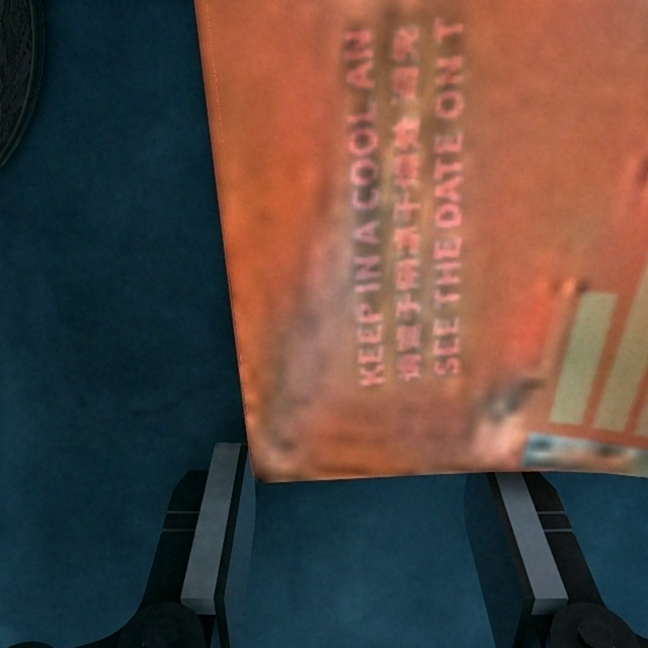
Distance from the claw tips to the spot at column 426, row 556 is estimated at 5.6 cm.
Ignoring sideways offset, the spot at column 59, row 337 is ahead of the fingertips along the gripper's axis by 3.2 cm.
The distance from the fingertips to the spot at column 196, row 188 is 7.1 cm.
